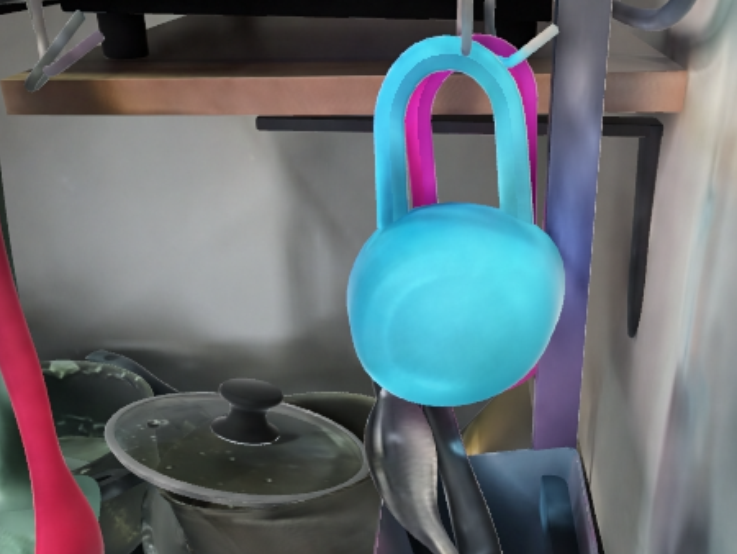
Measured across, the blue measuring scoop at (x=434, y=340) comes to 2.3 in.
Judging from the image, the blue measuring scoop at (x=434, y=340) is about 4.5 in long.
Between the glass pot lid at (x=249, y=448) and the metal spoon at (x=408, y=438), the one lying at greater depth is the glass pot lid.
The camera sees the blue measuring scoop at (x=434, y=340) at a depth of 11.0 in.
